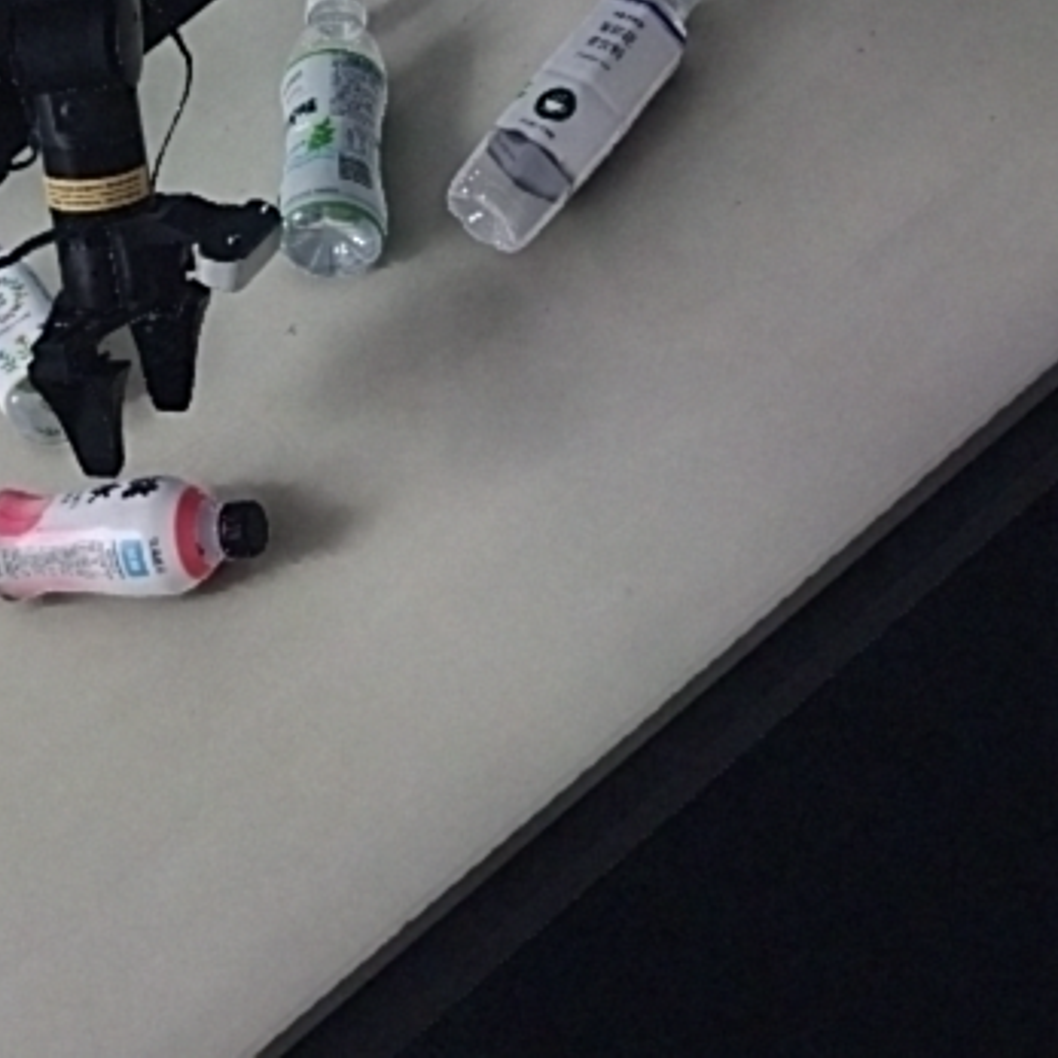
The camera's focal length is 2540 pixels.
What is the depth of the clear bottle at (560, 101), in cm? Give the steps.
Physical span ≈ 6.2 cm
Edge pixels: (532, 79), (612, 144)
Apparent span = √((612 − 532)² + (144 − 79)²) = 103 px
Depth = focal length × physical span ÷ apparent span = 2540 × 6.2 ÷ 103 = 152.9 cm
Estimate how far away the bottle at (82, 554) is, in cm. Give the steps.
Physical span ≈ 5.6 cm
Edge pixels: (79, 491), (85, 590)
Apparent span = √((85 − 79)² + (590 − 491)²) = 99 px
Depth = focal length × physical span ÷ apparent span = 2540 × 5.6 ÷ 99 = 143.7 cm
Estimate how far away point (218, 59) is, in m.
1.766
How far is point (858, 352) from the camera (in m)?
1.370
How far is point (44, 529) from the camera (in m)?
1.448
